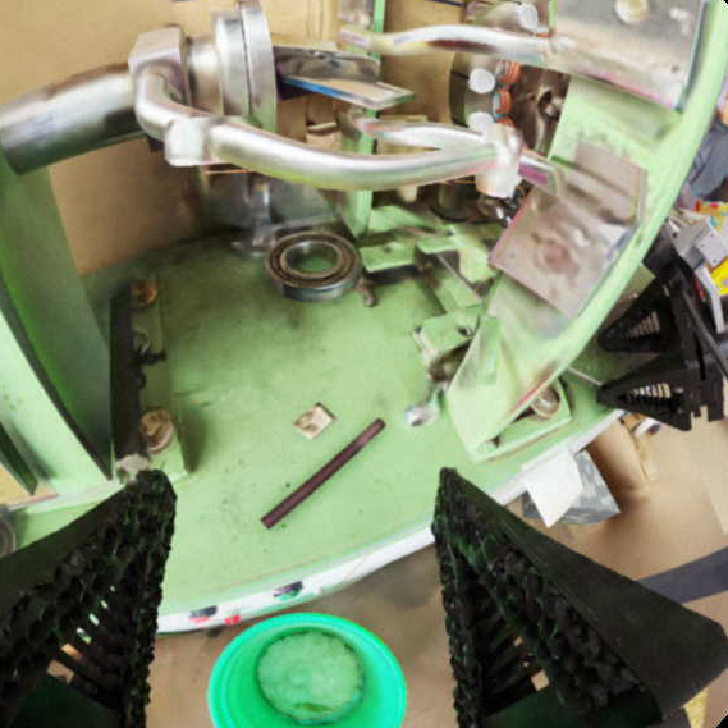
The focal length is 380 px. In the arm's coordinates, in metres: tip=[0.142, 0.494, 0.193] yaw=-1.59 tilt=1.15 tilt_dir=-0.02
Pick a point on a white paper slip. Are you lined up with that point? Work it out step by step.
White paper slip: at (564, 481)
Spot straight below the gripper: (304, 555)
Gap right in the picture ≈ 0.189 m
Gap up in the picture ≈ 0.038 m
Picture right, in the arm's axes = (cos(yaw), sin(yaw)) = (cos(-1.59), sin(-1.59)) = (-0.019, -1.000)
Picture up, in the arm's axes = (-sin(yaw), cos(yaw)) = (1.000, -0.019)
Move = gap right × picture right + gap up × picture up = 0.189 × (-0.019, -1.000) + 0.038 × (1.000, -0.019) = (0.034, -0.190) m
Target = tip + move = (0.142, 0.494) + (0.034, -0.190) = (0.176, 0.304) m
Length of the move = √(0.034² + (-0.190)²) = 0.193 m
Lined up (within 0.02 m)? 0.193 ≥ 0.02, so no
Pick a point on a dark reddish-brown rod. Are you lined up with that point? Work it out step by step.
Dark reddish-brown rod: at (370, 435)
Spot straight below the gripper: (304, 555)
Gap right in the picture ≈ 0.038 m
Gap up in the picture ≈ 0.070 m
Picture right, in the arm's axes = (cos(yaw), sin(yaw)) = (cos(-1.59), sin(-1.59)) = (-0.019, -1.000)
Picture up, in the arm's axes = (-sin(yaw), cos(yaw)) = (1.000, -0.019)
Move = gap right × picture right + gap up × picture up = 0.038 × (-0.019, -1.000) + 0.070 × (1.000, -0.019) = (0.069, -0.039) m
Target = tip + move = (0.142, 0.494) + (0.069, -0.039) = (0.211, 0.455) m
Length of the move = √(0.069² + (-0.039)²) = 0.079 m
Lined up (within 0.02 m)? 0.079 ≥ 0.02, so no
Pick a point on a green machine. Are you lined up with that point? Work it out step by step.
Green machine: at (603, 189)
Spot straight below the gripper: (304, 555)
Gap right in the picture ≈ 0.094 m
Gap up in the picture ≈ 0.066 m
Picture right, in the arm's axes = (cos(yaw), sin(yaw)) = (cos(-1.59), sin(-1.59)) = (-0.019, -1.000)
Picture up, in the arm's axes = (-sin(yaw), cos(yaw)) = (1.000, -0.019)
Move = gap right × picture right + gap up × picture up = 0.094 × (-0.019, -1.000) + 0.066 × (1.000, -0.019) = (0.064, -0.095) m
Target = tip + move = (0.142, 0.494) + (0.064, -0.095) = (0.206, 0.399) m
Length of the move = √(0.064² + (-0.095)²) = 0.115 m
Lined up (within 0.02 m)? 0.115 ≥ 0.02, so no
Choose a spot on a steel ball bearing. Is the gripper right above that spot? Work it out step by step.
Steel ball bearing: at (319, 243)
Spot straight below the gripper: (304, 555)
Gap right in the picture ≈ 0.009 m
Gap up in the picture ≈ 0.244 m
Picture right, in the arm's axes = (cos(yaw), sin(yaw)) = (cos(-1.59), sin(-1.59)) = (-0.019, -1.000)
Picture up, in the arm's axes = (-sin(yaw), cos(yaw)) = (1.000, -0.019)
Move = gap right × picture right + gap up × picture up = 0.009 × (-0.019, -1.000) + 0.244 × (1.000, -0.019) = (0.244, -0.014) m
Target = tip + move = (0.142, 0.494) + (0.244, -0.014) = (0.386, 0.480) m
Length of the move = √(0.244² + (-0.014)²) = 0.244 m
Lined up (within 0.02 m)? 0.244 ≥ 0.02, so no
